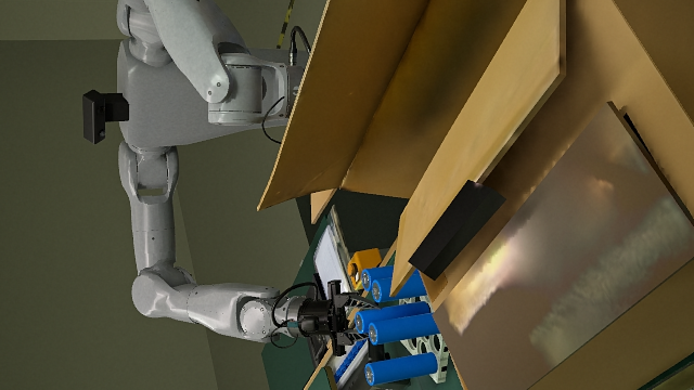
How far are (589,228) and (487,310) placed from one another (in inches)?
7.88

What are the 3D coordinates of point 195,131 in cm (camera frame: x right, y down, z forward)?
(-31.7, -13.3, 162.6)

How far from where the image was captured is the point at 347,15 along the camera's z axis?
85.3 centimetres

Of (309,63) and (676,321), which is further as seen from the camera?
(309,63)

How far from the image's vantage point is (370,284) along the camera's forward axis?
136.6 centimetres

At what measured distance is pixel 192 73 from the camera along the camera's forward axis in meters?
1.080

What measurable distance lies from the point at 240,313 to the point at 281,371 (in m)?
1.171

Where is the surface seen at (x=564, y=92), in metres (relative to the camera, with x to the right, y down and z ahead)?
(0.200, -0.094, 0.713)

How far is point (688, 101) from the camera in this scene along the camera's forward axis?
23.42 inches

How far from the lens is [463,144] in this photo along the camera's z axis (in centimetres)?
84.3

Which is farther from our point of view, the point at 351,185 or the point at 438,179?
the point at 351,185

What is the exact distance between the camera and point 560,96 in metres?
0.720

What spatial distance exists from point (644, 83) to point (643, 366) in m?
0.395

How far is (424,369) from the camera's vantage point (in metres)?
1.427

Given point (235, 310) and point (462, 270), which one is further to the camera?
point (235, 310)

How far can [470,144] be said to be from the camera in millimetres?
820

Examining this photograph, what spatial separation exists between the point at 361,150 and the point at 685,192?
59.2cm

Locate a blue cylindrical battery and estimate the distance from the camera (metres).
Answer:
(418,366), 1.422 metres
